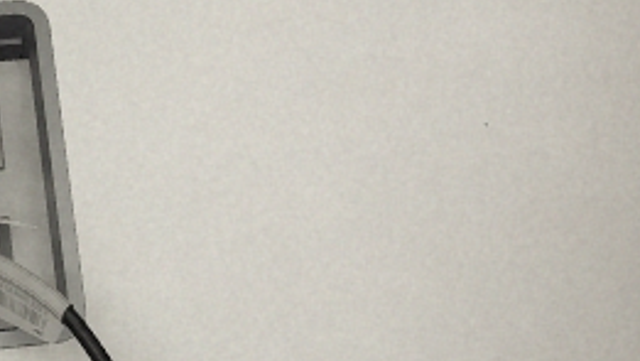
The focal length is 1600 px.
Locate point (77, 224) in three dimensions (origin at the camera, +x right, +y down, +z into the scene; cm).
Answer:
(-10.2, 1.9, 66.7)

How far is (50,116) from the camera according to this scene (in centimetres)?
67.9

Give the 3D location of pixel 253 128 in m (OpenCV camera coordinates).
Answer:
(-0.029, -0.023, 0.700)

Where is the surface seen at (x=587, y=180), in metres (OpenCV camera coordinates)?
(0.121, 0.000, 0.729)

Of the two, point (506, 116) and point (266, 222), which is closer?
point (266, 222)

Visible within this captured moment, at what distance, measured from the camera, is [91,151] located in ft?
2.230

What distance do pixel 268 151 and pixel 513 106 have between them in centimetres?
11.9

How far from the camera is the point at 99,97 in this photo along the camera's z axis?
2.261ft

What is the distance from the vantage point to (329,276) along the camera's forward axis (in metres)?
0.685

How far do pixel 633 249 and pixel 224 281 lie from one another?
18.8cm

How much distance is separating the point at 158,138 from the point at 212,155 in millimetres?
25

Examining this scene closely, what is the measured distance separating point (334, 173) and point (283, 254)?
45 mm

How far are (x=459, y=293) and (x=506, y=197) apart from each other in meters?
0.052

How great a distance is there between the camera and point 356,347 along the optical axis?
26.62 inches

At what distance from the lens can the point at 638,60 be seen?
0.758m

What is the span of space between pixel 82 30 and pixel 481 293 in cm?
20.9

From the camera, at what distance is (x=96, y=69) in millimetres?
693

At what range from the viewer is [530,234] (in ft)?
2.340

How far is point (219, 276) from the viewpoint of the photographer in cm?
67.3
